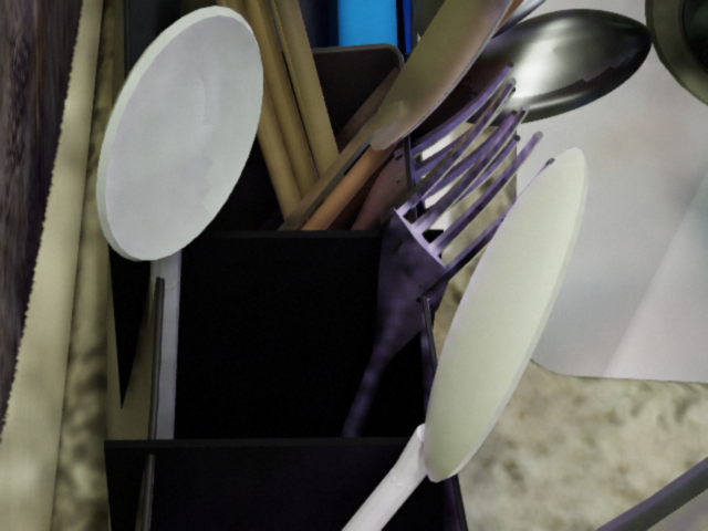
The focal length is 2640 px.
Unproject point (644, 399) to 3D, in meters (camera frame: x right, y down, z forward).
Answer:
(0.079, 0.037, 0.721)

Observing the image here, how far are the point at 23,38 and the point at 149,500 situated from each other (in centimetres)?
10.6

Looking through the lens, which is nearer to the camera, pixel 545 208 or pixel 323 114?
pixel 545 208

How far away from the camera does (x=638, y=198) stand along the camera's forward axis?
37.25 inches

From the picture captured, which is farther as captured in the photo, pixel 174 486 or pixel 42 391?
pixel 42 391

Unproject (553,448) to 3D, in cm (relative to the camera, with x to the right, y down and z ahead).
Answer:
(5.4, 4.9, 71.2)

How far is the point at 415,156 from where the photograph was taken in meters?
0.621

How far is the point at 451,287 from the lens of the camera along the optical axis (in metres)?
0.739

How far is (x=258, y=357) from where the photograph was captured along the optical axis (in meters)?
0.650

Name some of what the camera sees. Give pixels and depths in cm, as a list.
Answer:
- fork (395,299): 60.6 cm
- serving spoon (428,86): 61.0 cm
- pale utensil (527,257): 51.9 cm
- white spoon (193,75): 56.5 cm

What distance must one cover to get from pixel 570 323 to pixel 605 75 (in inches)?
12.06

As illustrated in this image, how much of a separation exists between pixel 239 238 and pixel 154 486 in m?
0.061

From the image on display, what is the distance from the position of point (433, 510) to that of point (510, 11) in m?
0.115

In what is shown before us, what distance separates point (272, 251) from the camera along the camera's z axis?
610 mm

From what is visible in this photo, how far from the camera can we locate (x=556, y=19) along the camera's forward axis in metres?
0.621

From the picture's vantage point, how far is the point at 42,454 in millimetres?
667

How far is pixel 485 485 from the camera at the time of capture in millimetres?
705
